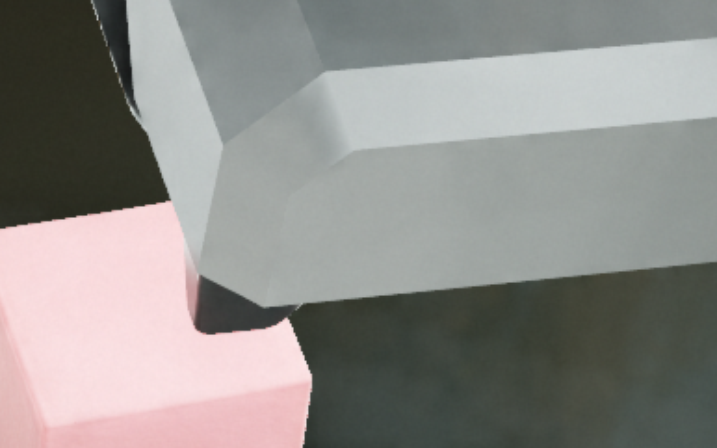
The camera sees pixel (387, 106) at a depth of 0.456 m.
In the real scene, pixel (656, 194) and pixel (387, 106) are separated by 0.033 m, point to point.
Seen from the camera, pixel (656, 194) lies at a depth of 0.473 m.
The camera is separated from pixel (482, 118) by 0.459 m.
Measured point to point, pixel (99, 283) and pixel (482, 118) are 0.160 m apart.
